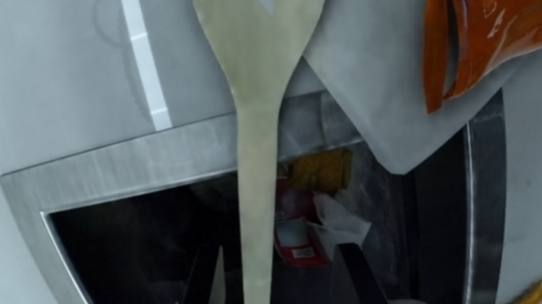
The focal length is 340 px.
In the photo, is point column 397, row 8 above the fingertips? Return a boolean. True.
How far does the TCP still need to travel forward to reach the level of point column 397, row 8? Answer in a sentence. The forward distance from the fingertips along the gripper's pointing direction to point column 397, row 8 is 0.008 meters.
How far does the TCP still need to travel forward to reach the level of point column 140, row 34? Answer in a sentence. The forward distance from the fingertips along the gripper's pointing direction to point column 140, row 34 is 0.010 meters.
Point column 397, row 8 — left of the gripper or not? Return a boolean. false
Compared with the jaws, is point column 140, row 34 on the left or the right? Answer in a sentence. With respect to the fingers, point column 140, row 34 is located on the left.
